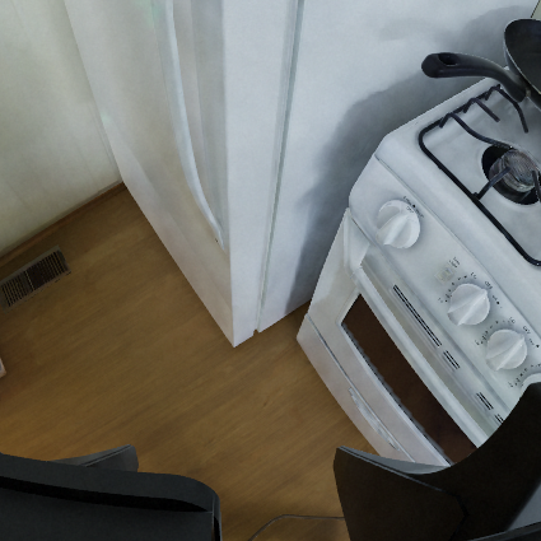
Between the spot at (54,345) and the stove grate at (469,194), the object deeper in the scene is the spot at (54,345).
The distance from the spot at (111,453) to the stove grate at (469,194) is 48.4 centimeters.
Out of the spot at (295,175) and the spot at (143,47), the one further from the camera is the spot at (295,175).
